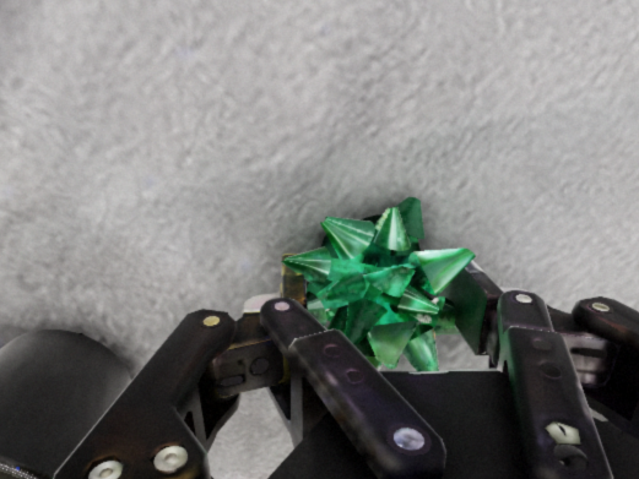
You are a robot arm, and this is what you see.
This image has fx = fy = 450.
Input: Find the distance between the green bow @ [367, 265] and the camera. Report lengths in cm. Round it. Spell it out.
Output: Sixteen centimetres
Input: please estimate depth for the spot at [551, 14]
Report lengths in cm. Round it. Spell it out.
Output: Fourteen centimetres
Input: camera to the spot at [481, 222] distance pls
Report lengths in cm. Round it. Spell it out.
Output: Seventeen centimetres
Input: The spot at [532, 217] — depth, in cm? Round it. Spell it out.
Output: Seventeen centimetres
